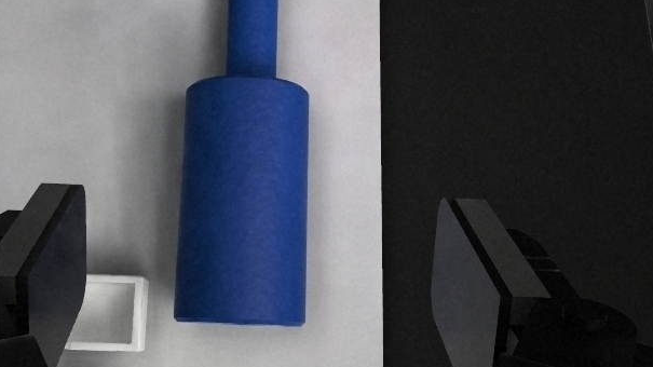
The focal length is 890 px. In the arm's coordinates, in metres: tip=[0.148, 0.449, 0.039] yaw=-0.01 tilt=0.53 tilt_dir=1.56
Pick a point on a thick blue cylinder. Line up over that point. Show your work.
Thick blue cylinder: pixel (227, 261)
Going straight down, the gripper lands at: (254, 271)
Gap right in the picture ≈ -0.006 m
Gap up in the picture ≈ 0.002 m
Picture right, in the arm's axes = (cos(yaw), sin(yaw)) = (cos(-0.01), sin(-0.01)) = (1.000, -0.010)
Picture up, in the arm's axes = (-sin(yaw), cos(yaw)) = (0.010, 1.000)
Move = gap right · picture right + gap up · picture up = -0.006 · (1.000, -0.010) + 0.002 · (0.010, 1.000) = (-0.006, 0.002) m
Goal = tip + move = (0.148, 0.449) + (-0.006, 0.002) = (0.142, 0.451) m
Length of the move = √((-0.006)² + 0.002²) = 0.006 m
Lined up already (within 0.02 m)? 0.006 < 0.02, so yes
